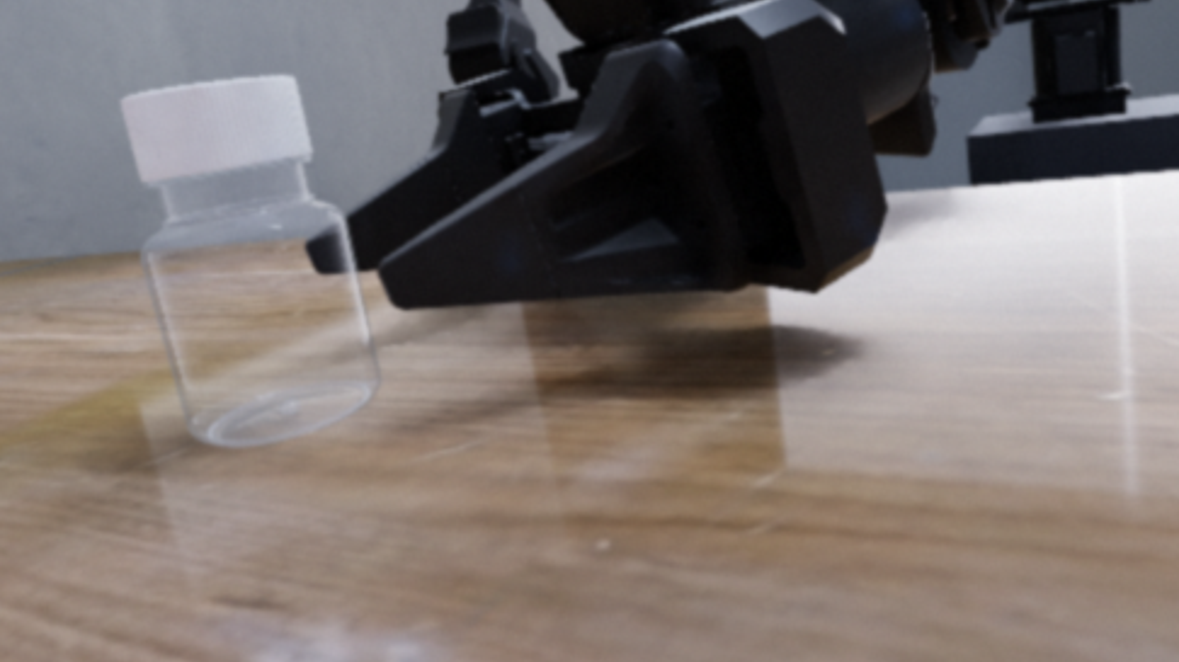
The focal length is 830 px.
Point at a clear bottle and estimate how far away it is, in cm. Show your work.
Pixel: (304, 323)
Opposite edges: (228, 170), (287, 438)
Size in pixels = √((287 - 228)² + (438 - 170)²) = 274 px
Physical size ≈ 6.1 cm
Depth = focal length × physical size / size in pixels = 830 × 6.1 / 274 = 18.5 cm
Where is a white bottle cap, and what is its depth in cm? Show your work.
Pixel: (255, 115)
Opposite edges: (209, 82), (223, 169)
Size in pixels = √((223 - 209)² + (169 - 82)²) = 88 px
Physical size ≈ 1.8 cm
Depth = focal length × physical size / size in pixels = 830 × 1.8 / 88 = 17.0 cm
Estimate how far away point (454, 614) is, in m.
0.11
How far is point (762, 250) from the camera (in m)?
0.20
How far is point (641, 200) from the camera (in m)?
0.20
